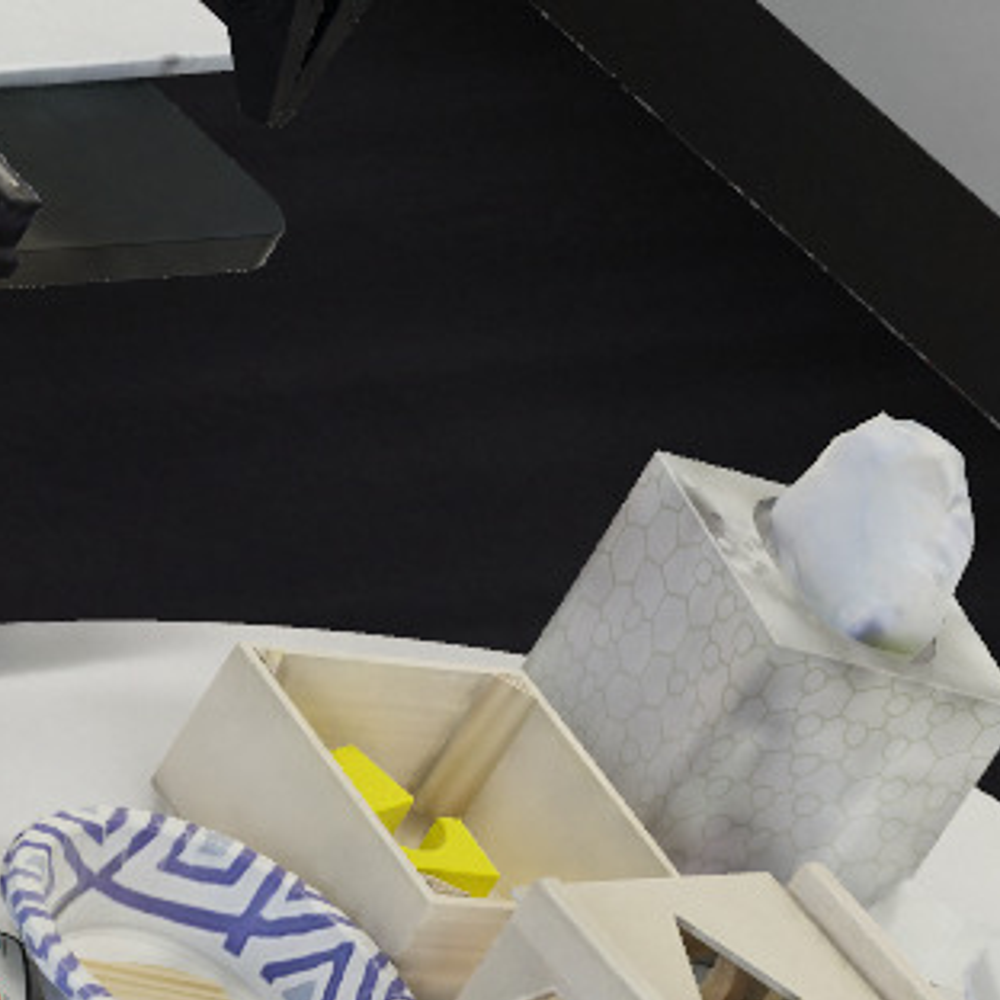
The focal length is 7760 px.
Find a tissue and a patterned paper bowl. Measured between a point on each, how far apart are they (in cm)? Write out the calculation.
Tissue: at (841, 517), depth ≈ 262.3 cm
Patterned paper bowl: at (193, 918), depth ≈ 248.3 cm
Difference across the image ≈ 24.4 cm
Depth difference = 262.3 − 248.3 = 14.0 cm
Straight-line distance = √(difference across the image² + depth difference²) = √(24.4² + 14.0²) = 28.1 cm
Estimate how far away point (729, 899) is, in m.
2.434
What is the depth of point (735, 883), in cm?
244.5
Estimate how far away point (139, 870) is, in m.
2.471
